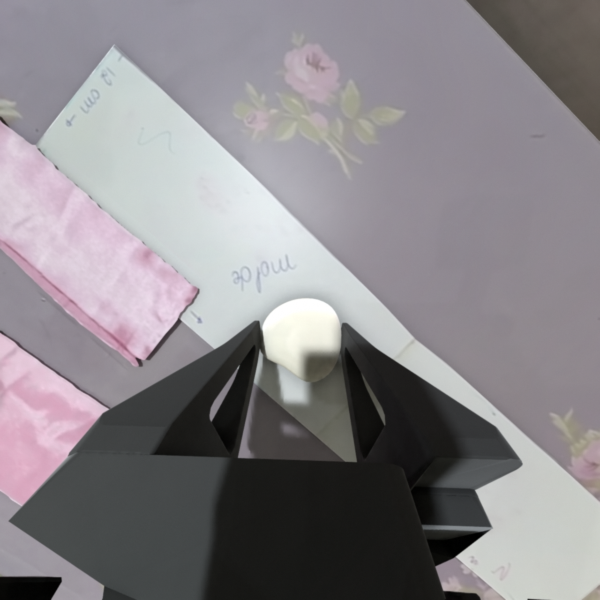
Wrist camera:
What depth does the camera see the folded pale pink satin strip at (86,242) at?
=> About 12.9 centimetres.
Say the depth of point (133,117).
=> Looks like 12.4 centimetres.
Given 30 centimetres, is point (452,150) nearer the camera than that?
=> Yes
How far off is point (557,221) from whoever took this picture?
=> It's about 12.8 centimetres away.
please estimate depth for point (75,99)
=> The camera is 12.3 centimetres from point (75,99).
